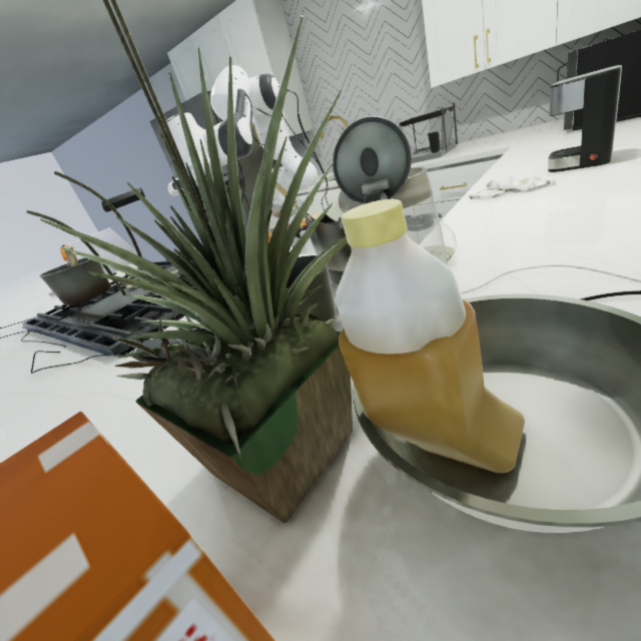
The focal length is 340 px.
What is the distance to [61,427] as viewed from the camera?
0.210 metres

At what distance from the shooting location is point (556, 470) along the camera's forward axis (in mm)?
275

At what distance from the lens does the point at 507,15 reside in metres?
1.743

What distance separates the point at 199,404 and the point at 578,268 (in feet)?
2.126

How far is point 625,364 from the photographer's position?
0.309m

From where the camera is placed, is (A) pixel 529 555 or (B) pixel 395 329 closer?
(B) pixel 395 329

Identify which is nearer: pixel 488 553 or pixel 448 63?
pixel 488 553

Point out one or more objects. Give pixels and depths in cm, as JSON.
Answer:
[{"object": "bottle", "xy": [419, 365], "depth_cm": 22.1}, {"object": "coffee machine", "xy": [601, 96], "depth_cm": 97.5}, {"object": "black stove grate", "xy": [135, 305], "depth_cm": 102.1}, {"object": "potted plant", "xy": [291, 377], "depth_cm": 30.7}]

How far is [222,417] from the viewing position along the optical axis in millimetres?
267

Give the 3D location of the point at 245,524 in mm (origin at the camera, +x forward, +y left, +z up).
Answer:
(351, 77, -209)

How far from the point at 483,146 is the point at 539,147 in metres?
0.509

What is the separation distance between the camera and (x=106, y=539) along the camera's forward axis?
131 mm

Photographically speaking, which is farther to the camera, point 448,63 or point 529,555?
point 448,63

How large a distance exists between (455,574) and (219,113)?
1223mm

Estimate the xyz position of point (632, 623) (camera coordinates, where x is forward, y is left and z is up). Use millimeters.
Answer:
(218, -199, -193)

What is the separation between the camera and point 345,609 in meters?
0.266

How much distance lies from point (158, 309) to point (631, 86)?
6.787 feet

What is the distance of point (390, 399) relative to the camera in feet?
0.843
